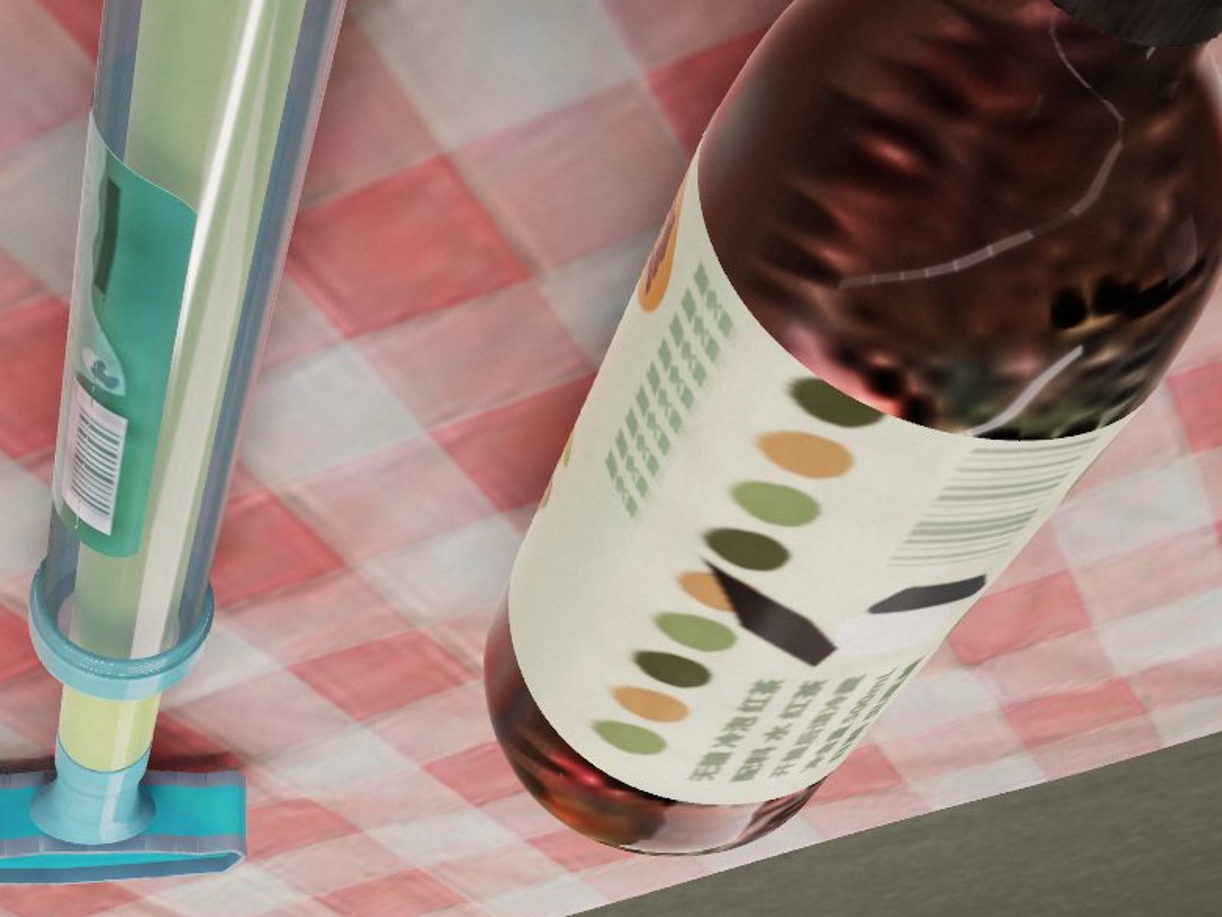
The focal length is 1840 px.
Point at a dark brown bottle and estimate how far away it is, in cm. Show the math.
Position in the image: (805, 542)
Opposite edges: (635, 288), (1041, 524)
Apparent span = √((1041 − 635)² + (524 − 288)²) = 470 px
Real span ≈ 6.2 cm
Distance from the camera = focal length × real span ÷ apparent span = 1840 × 6.2 ÷ 470 = 24.3 cm
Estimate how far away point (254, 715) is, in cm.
39.0
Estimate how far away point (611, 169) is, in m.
0.266
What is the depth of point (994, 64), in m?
0.197
